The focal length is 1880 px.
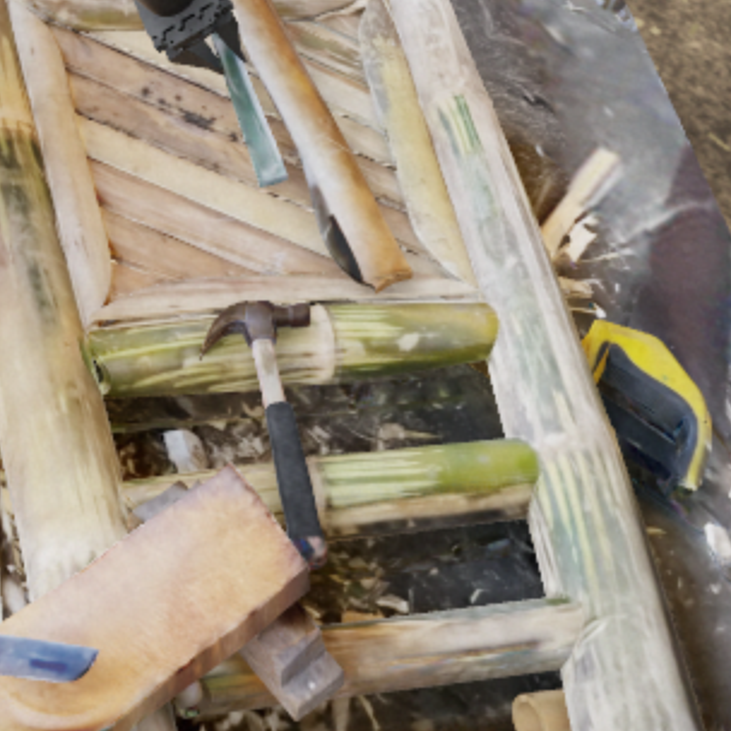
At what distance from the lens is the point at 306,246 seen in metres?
1.78

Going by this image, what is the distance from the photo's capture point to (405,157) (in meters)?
1.86

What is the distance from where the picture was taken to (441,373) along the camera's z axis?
1.85 metres

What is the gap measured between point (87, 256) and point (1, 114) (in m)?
0.17

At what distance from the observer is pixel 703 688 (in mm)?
1729

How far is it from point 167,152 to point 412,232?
0.25 meters

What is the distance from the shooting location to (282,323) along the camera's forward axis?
1678 millimetres

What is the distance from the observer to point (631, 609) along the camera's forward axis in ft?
5.24

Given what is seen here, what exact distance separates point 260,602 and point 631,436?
541 mm

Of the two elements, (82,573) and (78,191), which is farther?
(78,191)

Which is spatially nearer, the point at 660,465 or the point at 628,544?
the point at 628,544

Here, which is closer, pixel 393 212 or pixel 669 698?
pixel 669 698

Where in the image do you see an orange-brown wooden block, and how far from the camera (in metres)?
(183, 563), 1.406 metres

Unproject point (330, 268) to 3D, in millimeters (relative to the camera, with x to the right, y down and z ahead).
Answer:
(-33, -91, 1770)

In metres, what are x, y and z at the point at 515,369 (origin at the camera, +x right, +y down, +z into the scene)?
(0.137, 0.004, 1.731)

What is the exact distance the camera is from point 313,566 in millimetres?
1547

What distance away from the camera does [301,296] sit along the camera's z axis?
172.6 centimetres

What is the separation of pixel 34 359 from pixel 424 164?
0.47m
